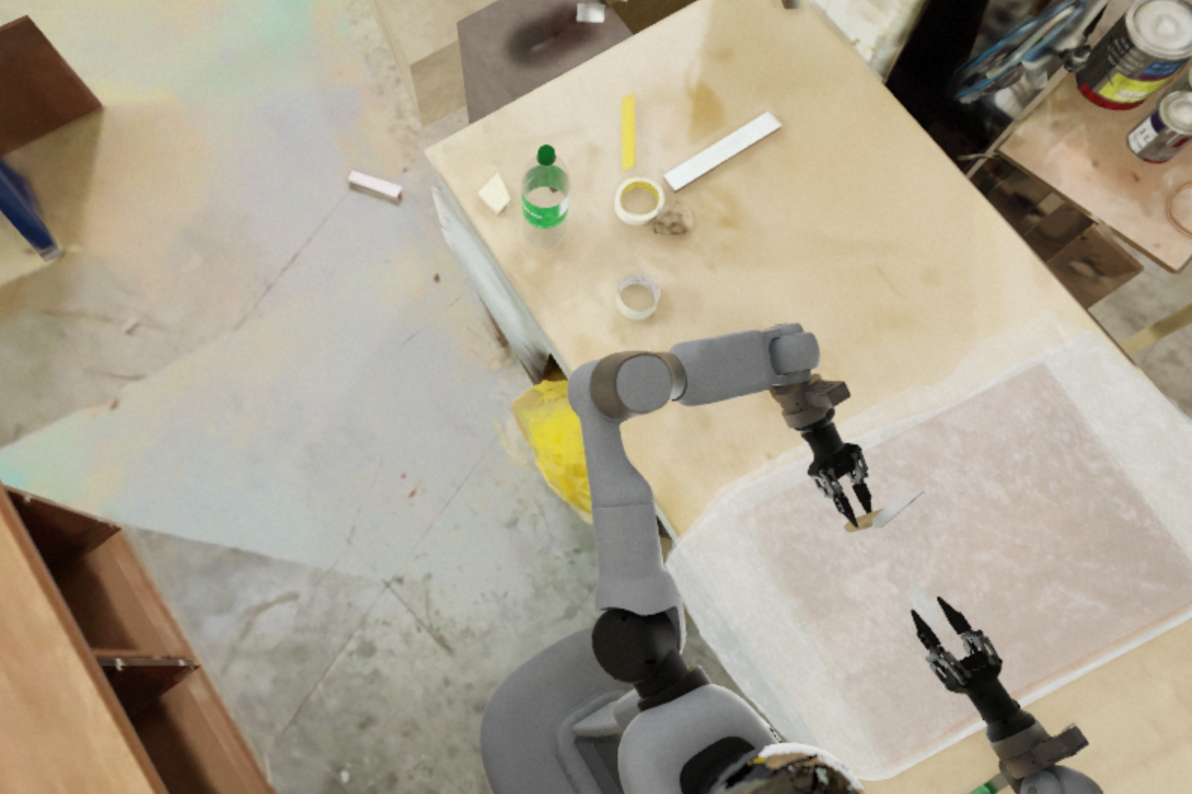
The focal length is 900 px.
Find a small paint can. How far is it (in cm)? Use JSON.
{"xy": [1158, 130], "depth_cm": 186.6}
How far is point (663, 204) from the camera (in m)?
1.836
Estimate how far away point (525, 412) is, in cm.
230.4
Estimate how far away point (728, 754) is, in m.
1.112
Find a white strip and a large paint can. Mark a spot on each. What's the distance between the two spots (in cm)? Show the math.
White strip: at (722, 154), depth ≈ 187.8 cm
Large paint can: at (1165, 18), depth ≈ 184.4 cm
Difference in the image plane ≈ 93.8 cm
Depth difference = 187.8 - 184.4 = 3.4 cm
Distance = √(difference in the image plane² + depth difference²) = √(93.8² + 3.4²) = 93.9 cm
